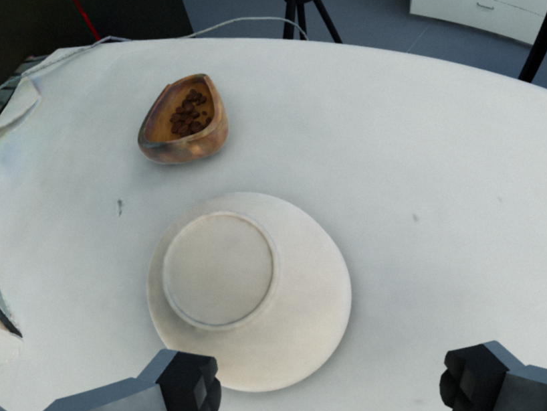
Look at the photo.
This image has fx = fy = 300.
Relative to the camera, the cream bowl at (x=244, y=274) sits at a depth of 12 cm.
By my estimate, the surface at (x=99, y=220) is 22 cm from the camera.
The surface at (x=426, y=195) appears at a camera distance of 19 cm.
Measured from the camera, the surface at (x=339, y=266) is 15 cm away.
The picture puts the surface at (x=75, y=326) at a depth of 18 cm.
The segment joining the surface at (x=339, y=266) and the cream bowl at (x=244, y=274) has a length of 5 cm.
